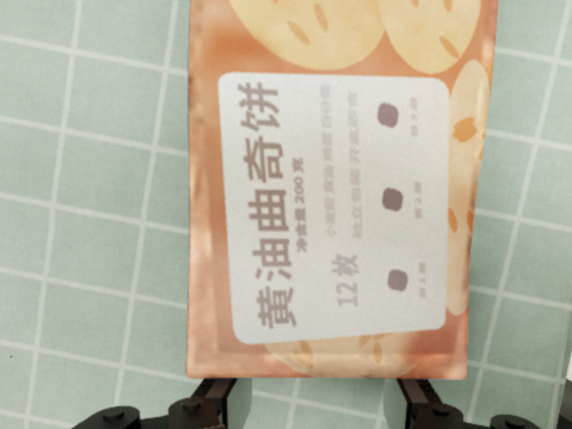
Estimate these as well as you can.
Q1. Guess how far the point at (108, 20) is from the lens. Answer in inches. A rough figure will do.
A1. The camera is separated from the point at (108, 20) by 9 inches.

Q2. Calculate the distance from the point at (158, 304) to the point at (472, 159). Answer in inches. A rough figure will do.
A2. Measured in 3D, the distance from the point at (158, 304) to the point at (472, 159) is 6 inches.

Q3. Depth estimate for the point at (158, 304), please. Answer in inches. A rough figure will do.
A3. The point at (158, 304) is at a depth of 8 inches.

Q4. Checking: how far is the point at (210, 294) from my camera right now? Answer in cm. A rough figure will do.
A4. Looking through the camera, the point at (210, 294) is about 12 centimeters away.

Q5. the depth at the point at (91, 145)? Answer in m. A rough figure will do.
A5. The distance from the camera to the point at (91, 145) is 0.23 meters.

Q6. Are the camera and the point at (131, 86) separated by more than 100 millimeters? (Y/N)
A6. Y

